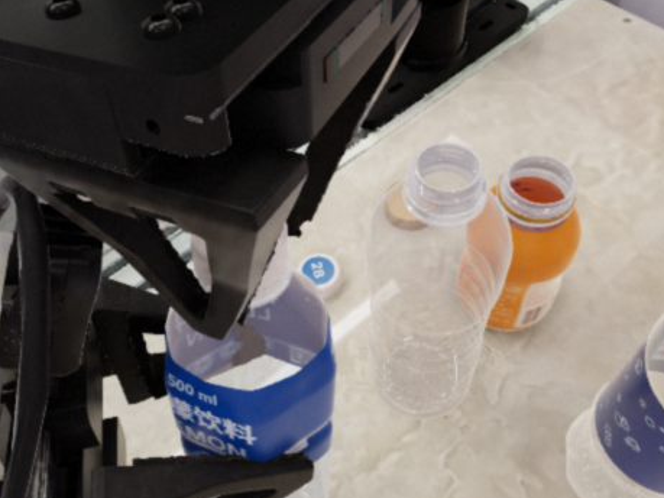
### What's the distance from my viewpoint to the surface at 449,219? Round it. Write numbers in words.
twenty-three centimetres

### Let me know the depth of the clear bottle seen at 460,252. Round it. Write numbers in words.
twenty-four centimetres

### Give me the range from the camera to the surface at 543,268. Round it. Write numbers in words.
thirty-four centimetres

### Tell me if the surface at 255,413 is nearer to the camera than 9.4 centimetres. Yes or no?
no

### Tell me how far into the scene the surface at 608,177 sits, measured from the camera. Round it. Write numbers in words.
forty-seven centimetres

### Can you tell if the surface at 599,151 is closer to the camera than the surface at 143,10? Yes or no?
no

### Let me know the depth of the surface at 3,99. Round it. Write numbers in words.
ten centimetres

